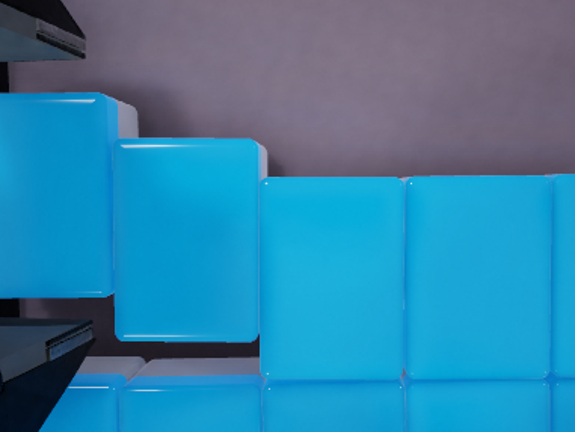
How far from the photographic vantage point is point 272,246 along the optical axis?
152 millimetres

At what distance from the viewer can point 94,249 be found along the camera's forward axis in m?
0.155

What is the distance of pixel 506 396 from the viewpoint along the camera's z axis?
150 mm

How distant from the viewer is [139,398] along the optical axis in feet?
0.513

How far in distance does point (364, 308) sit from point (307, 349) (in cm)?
1.8

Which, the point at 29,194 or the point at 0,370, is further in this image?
the point at 29,194

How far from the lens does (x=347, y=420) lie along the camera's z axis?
15.3cm

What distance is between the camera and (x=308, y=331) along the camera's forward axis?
15.2 cm

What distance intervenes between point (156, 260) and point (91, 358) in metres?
0.047

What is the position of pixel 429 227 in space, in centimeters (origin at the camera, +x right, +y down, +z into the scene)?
(3.5, 0.3, 14.9)

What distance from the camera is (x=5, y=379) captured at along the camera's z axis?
12.6cm

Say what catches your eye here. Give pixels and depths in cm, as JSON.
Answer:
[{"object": "blue tile", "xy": [56, 218], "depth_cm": 15.5}]

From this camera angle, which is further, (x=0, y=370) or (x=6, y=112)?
(x=6, y=112)

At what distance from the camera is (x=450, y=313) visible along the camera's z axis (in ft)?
0.492

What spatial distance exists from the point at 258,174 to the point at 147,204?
0.029 meters

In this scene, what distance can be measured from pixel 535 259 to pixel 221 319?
80 mm

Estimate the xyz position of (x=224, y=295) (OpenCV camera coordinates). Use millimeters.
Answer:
(-16, 20, 153)
